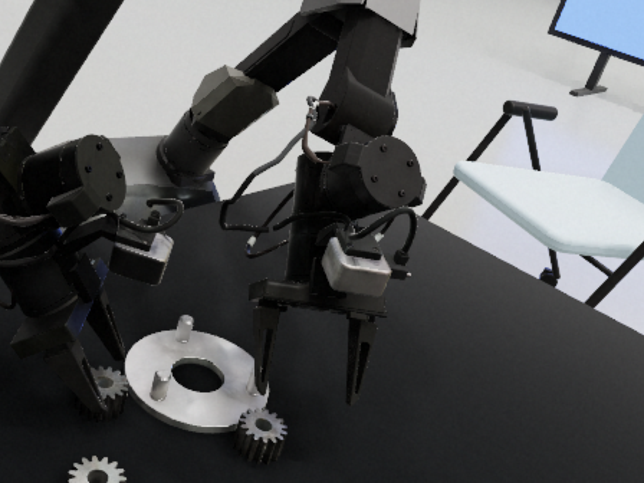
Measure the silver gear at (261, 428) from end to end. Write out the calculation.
Actual size ≈ 4.5 cm
Endpoints: (252, 459), (268, 409)
Apparent size = √((268 − 252)² + (459 − 409)²) = 52 px
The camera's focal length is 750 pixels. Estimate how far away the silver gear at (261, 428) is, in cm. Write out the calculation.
Depth = focal length × actual size / apparent size = 750 × 4.5 / 52 = 64.9 cm
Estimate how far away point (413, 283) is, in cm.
98.1
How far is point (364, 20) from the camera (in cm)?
69.6
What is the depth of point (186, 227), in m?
0.966
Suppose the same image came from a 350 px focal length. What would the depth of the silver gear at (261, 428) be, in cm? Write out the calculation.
Depth = focal length × actual size / apparent size = 350 × 4.5 / 52 = 30.3 cm
